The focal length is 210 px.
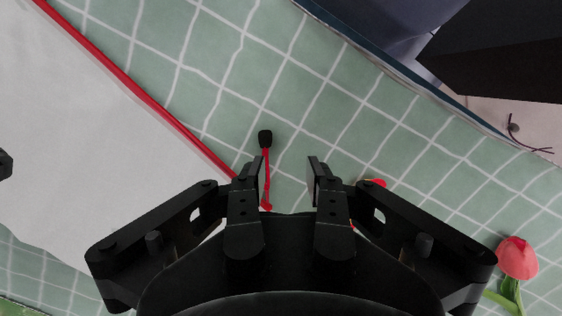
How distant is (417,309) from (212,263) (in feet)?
0.186

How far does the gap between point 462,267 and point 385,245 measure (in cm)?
3.1

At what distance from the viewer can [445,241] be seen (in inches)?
2.82

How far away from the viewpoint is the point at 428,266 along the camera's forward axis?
71 mm

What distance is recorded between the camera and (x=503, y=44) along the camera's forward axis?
27.7cm

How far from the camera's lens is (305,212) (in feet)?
0.297

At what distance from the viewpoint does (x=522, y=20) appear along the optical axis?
10.70 inches

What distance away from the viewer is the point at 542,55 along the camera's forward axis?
0.831 ft

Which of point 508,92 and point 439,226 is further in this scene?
point 508,92

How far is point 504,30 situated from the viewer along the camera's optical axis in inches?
11.35

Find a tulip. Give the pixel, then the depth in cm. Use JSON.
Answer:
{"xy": [511, 263], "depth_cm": 21.7}

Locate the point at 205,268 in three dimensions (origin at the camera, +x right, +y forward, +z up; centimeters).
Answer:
(-2.3, 6.3, -3.3)

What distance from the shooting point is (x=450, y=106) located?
0.591ft

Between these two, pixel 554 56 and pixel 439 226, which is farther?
pixel 554 56

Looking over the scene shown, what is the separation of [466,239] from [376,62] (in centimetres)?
14.5

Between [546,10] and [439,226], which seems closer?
[439,226]

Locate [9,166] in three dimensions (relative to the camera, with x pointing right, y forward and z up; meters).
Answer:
(-0.202, 0.155, -0.006)

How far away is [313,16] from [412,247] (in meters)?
0.166
